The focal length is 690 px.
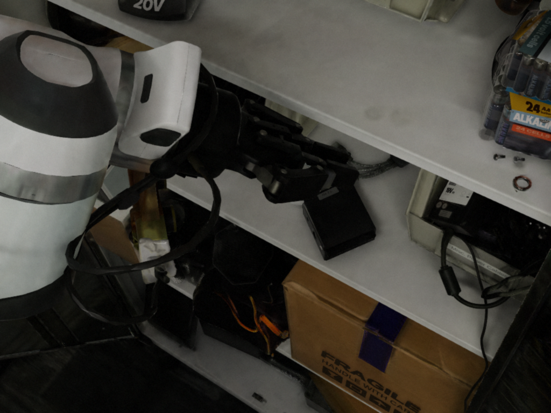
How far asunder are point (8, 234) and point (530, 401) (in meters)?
0.593

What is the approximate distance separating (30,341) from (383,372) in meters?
1.082

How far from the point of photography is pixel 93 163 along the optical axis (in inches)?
16.33

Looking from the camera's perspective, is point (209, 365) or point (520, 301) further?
point (209, 365)

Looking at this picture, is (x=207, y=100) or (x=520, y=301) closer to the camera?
(x=207, y=100)

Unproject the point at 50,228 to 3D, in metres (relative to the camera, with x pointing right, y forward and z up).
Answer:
(-0.138, 0.421, -0.013)

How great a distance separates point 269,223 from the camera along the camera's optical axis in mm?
987

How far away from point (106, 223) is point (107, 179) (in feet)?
0.437

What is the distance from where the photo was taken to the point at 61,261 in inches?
17.60

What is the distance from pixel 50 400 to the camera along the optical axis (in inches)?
77.00

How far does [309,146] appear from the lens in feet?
2.012

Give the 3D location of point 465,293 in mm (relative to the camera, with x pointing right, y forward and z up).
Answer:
(251, 905, -116)

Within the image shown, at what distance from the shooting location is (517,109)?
1.957 ft

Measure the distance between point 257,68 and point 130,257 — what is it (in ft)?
2.668

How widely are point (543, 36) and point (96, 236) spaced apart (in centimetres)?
108.6

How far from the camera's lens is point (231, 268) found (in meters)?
1.190

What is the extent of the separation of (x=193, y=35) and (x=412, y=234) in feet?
1.255

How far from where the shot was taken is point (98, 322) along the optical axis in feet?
5.803

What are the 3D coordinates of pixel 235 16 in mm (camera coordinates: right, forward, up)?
(-45, 766, 213)

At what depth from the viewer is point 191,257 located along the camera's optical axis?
1307mm

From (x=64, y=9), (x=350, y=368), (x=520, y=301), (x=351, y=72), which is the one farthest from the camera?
(x=350, y=368)

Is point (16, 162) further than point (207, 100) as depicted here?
No

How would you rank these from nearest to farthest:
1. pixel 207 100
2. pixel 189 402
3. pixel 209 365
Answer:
pixel 207 100 → pixel 209 365 → pixel 189 402
